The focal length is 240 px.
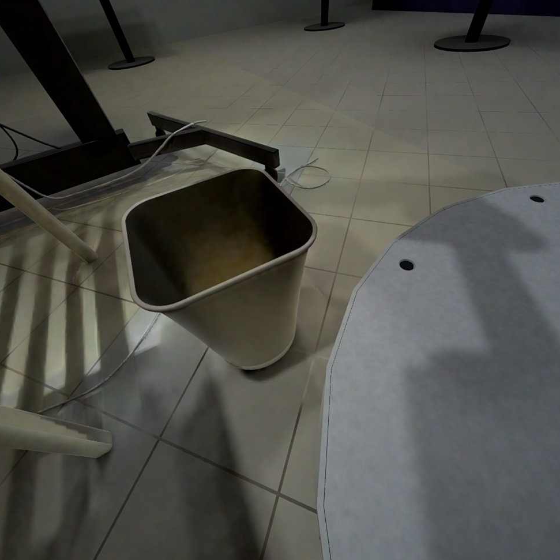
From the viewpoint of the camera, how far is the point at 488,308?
0.167m

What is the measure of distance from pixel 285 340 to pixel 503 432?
0.993 ft

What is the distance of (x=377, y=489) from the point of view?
0.117 m

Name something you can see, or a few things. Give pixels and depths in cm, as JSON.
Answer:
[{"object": "beige bin", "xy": [210, 239], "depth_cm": 40.2}, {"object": "cream slatted chair", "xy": [11, 422], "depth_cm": 26.8}]

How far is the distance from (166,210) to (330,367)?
12.02 inches

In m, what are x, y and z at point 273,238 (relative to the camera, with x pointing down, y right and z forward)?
(-0.069, -0.010, 0.402)

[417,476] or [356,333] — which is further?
[356,333]

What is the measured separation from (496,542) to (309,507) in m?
0.295

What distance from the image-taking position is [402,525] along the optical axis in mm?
109

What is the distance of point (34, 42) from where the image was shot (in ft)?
1.990

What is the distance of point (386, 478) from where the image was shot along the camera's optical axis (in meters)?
0.120

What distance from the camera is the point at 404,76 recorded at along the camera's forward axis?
1.367 m

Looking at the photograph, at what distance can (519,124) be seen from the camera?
898 mm

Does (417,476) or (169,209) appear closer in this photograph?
(417,476)

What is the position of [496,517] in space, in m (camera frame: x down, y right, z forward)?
(0.103, 0.095, 0.108)

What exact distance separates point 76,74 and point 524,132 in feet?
4.767

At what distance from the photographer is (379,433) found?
131 millimetres
